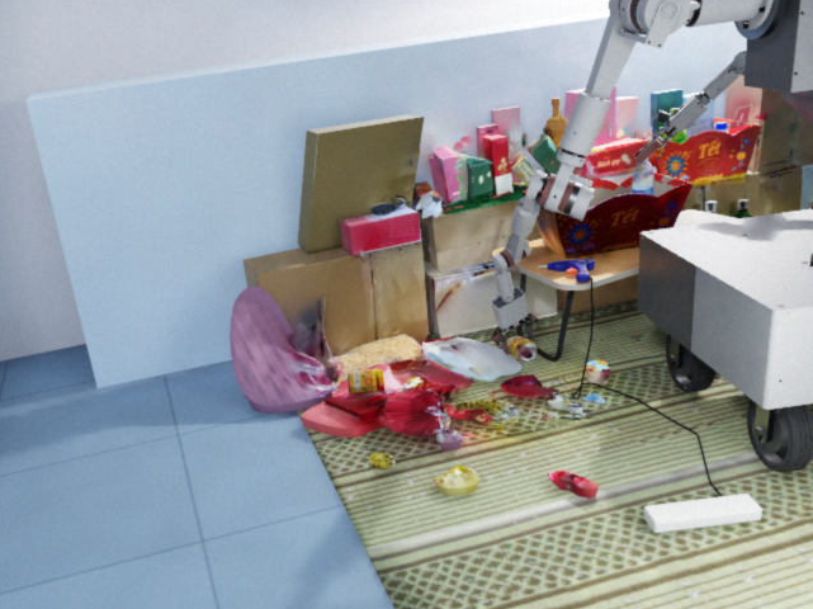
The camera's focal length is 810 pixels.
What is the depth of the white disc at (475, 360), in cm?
219.7
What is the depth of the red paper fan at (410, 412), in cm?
199.5
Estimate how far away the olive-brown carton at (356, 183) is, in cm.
233.4
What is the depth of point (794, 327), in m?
1.418
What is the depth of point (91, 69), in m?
2.523
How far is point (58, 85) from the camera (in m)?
2.515
